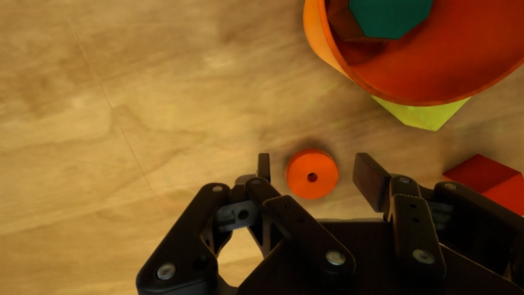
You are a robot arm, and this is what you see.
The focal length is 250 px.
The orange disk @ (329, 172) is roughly 36mm across.
